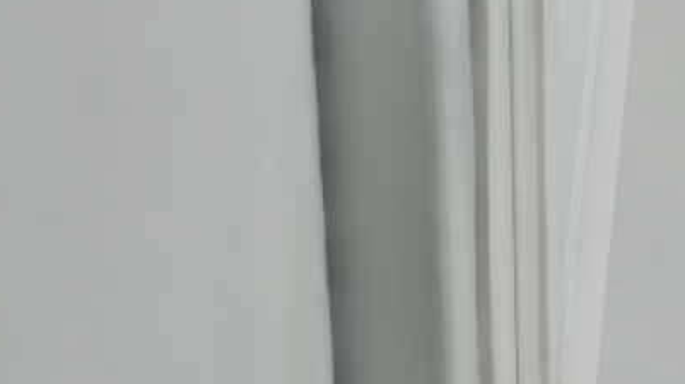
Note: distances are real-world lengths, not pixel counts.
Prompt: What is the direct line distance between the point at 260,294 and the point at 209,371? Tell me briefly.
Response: ~2.3 cm

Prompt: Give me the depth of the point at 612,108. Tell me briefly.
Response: 55.8 cm, roughly.

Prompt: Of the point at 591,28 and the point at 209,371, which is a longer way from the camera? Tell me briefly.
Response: The point at 591,28 lies farther out.

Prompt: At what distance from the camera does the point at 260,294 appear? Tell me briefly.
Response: 26.2 cm.

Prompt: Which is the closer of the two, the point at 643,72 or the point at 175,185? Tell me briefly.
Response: It's the point at 175,185.

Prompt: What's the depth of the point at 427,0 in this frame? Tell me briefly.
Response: 28.2 cm, roughly.

